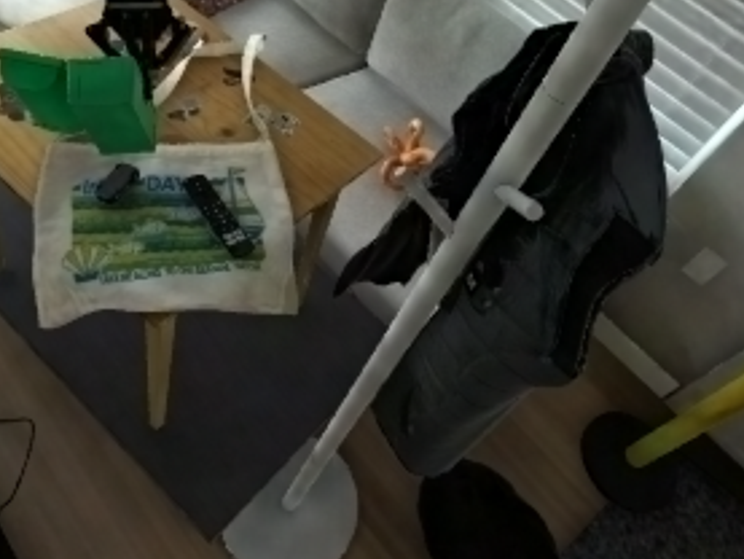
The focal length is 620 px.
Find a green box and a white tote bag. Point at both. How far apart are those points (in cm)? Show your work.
Green box: at (73, 98), depth ≈ 70.8 cm
White tote bag: at (71, 278), depth ≈ 79.9 cm
Gap in the image plane ≈ 21.9 cm
Depth gap = 79.9 - 70.8 = 9.1 cm
Total distance = √(gap in the image plane² + depth gap²) = √(21.9² + 9.1²) = 23.7 cm
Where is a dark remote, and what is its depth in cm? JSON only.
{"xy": [208, 202], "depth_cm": 89.7}
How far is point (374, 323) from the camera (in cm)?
148.6
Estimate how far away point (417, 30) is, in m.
1.87
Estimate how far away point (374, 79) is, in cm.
206.4
